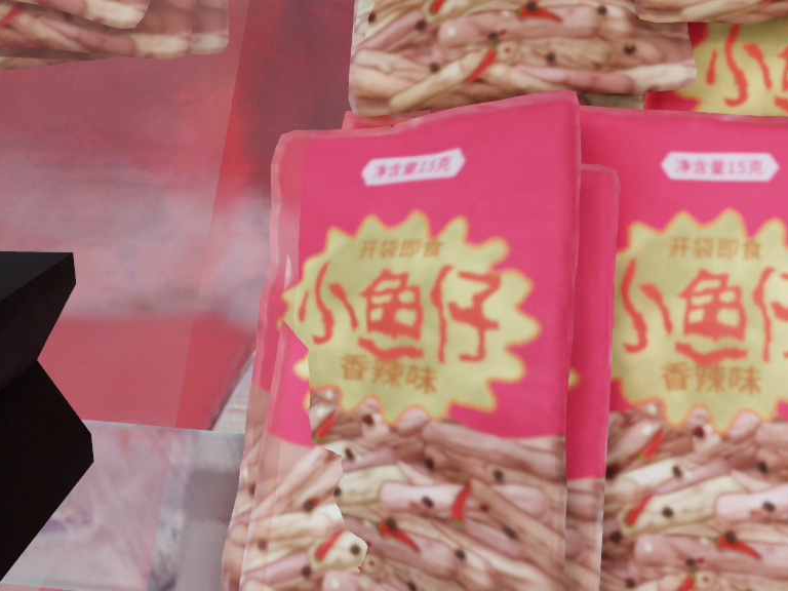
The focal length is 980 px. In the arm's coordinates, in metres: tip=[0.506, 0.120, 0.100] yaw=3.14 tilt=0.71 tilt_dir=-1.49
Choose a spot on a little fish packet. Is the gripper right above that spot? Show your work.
Little fish packet: at (416, 266)
Spot straight below the gripper: (492, 494)
Offset right in the image ≈ -0.016 m
Offset up in the image ≈ 0.046 m
Image right, in the arm's axes = (cos(yaw), sin(yaw)) = (cos(3.14), sin(3.14)) = (-1.000, 0.002)
Image up, in the arm's axes = (-sin(yaw), cos(yaw)) = (-0.002, -1.000)
Move = offset right × image right + offset up × image up = -0.016 × (-1.000, 0.002) + 0.046 × (-0.002, -1.000) = (0.016, -0.046) m
Goal = tip + move = (0.506, 0.120) + (0.016, -0.046) = (0.522, 0.074) m
Distance to move = √(0.016² + (-0.046)²) = 0.049 m
Lined up (within 0.02 m)? 0.049 ≥ 0.02, so no
